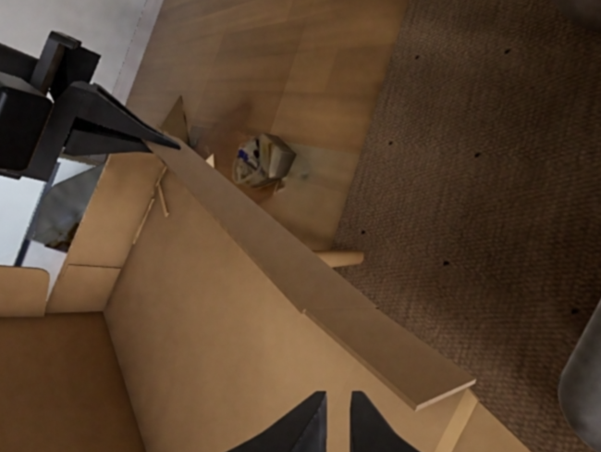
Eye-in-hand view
estimated 3D distance, pixel 80,150 to pixel 190,319: 144 mm
pixel 80,150 depth (from camera): 280 mm
distance camera to pixel 66,287: 399 mm
pixel 190,319 depth from viewpoint: 299 mm
pixel 103,288 to pixel 224,192 straight line: 233 mm
real distance pixel 215,182 to pixel 66,287: 220 mm
pixel 224,192 behind pixel 307,286 (depth): 94 mm
